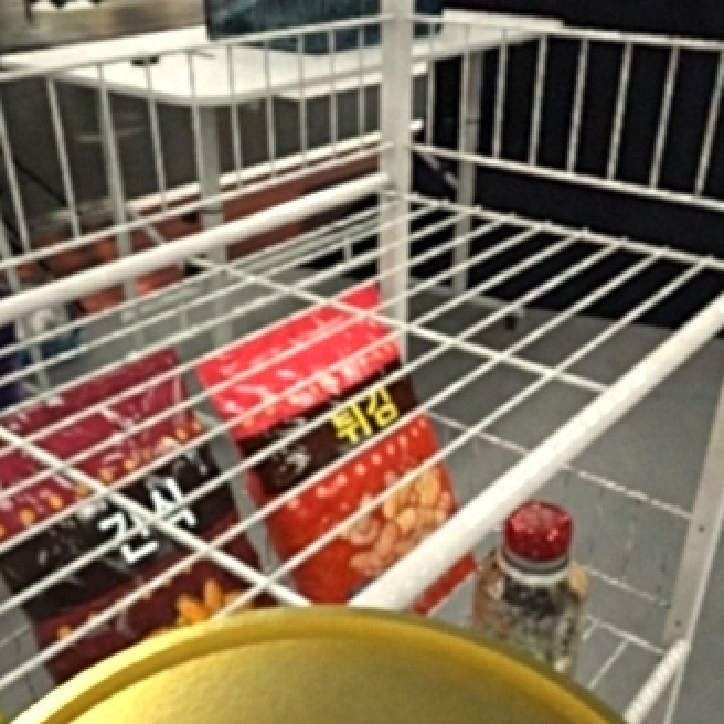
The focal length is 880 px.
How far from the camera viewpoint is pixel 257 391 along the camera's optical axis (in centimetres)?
51.9

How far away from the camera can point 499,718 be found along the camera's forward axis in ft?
0.285

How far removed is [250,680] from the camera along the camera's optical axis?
0.298 feet

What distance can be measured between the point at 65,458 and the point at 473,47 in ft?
5.363

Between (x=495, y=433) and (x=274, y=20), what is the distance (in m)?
0.953

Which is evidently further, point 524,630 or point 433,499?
point 433,499

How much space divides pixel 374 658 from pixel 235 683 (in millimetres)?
15

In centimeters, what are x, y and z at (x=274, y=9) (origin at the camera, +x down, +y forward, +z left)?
(-66.2, 173.0, 16.5)

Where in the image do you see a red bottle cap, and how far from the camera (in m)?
(539, 519), 0.485 m

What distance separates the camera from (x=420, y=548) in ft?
0.775

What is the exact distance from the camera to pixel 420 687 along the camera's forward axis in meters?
0.090

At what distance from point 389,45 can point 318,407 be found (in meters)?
0.226

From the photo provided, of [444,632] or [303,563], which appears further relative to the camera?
[303,563]

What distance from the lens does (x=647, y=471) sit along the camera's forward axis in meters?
1.815

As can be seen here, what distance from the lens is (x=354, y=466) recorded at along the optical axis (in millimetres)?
534

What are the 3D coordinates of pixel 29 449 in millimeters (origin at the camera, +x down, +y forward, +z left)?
(31, 302, 115)

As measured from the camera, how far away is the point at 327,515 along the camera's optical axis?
52.3 centimetres

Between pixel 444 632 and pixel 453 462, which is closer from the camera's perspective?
pixel 444 632
